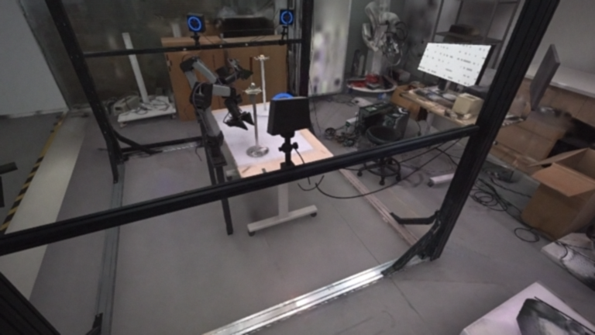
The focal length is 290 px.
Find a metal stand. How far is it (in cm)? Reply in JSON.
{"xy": [261, 149], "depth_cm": 178.7}
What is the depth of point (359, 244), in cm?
202.2
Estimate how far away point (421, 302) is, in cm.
167.8
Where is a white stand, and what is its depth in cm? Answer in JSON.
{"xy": [262, 108], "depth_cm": 231.2}
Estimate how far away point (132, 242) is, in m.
2.020
